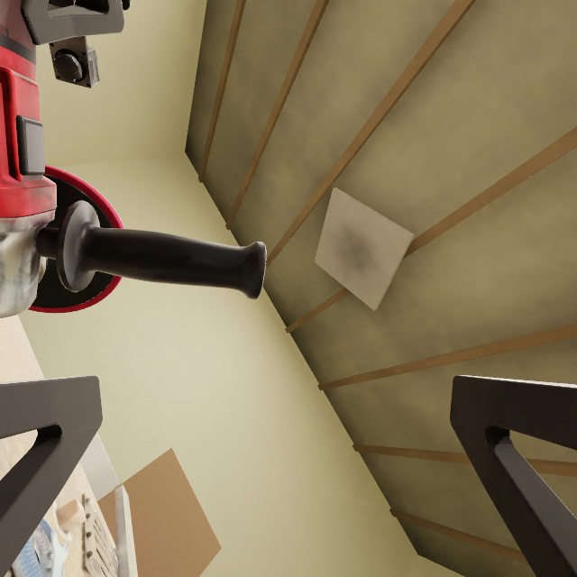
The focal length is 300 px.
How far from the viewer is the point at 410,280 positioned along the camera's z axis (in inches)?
74.23

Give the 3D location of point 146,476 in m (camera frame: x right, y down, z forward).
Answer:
(-0.638, 0.845, 1.343)

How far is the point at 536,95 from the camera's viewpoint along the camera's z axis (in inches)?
45.33

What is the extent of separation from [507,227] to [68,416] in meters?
1.719

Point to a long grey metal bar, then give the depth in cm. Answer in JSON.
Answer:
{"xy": [128, 568], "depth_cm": 53.7}

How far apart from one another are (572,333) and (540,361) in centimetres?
23.6

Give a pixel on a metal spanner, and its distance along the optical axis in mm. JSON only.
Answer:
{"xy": [57, 567], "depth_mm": 292}

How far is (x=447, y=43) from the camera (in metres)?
1.306

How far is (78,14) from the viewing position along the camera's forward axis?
0.524 feet

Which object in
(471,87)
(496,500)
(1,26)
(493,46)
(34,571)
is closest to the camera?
(496,500)

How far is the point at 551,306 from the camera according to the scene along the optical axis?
136.3cm

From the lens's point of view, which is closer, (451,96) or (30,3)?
(30,3)

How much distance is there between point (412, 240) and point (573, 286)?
0.747 meters

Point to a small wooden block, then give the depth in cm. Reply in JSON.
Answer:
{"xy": [75, 515], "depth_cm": 40.9}

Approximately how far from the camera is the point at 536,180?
4.077 feet

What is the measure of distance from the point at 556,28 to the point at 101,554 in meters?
1.928

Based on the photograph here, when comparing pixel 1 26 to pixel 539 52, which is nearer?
pixel 1 26

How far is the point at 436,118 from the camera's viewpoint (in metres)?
1.444

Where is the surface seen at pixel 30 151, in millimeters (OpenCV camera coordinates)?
(-121, -64, 140)

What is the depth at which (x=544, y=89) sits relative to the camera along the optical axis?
1131mm
